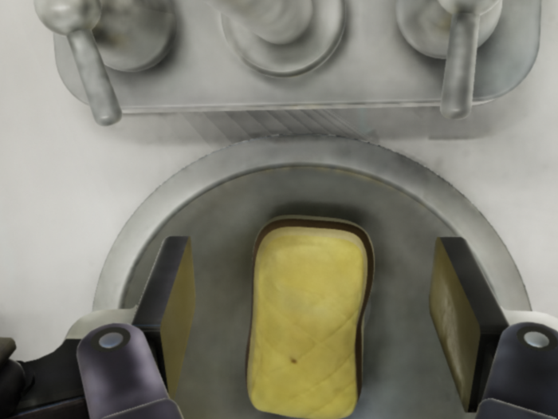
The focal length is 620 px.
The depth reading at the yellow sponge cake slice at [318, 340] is 24.3cm.
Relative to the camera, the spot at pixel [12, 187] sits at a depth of 23.6cm.
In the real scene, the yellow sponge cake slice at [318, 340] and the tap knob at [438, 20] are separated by 13.3cm, point to point.
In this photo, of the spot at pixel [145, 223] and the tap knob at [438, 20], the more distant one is the spot at pixel [145, 223].
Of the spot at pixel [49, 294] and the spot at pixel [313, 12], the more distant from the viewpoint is the spot at pixel [49, 294].
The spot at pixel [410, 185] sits 21.2cm from the camera.
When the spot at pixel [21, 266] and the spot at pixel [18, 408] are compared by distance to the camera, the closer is the spot at pixel [18, 408].
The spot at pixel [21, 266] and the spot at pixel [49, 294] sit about 1.5cm from each other.
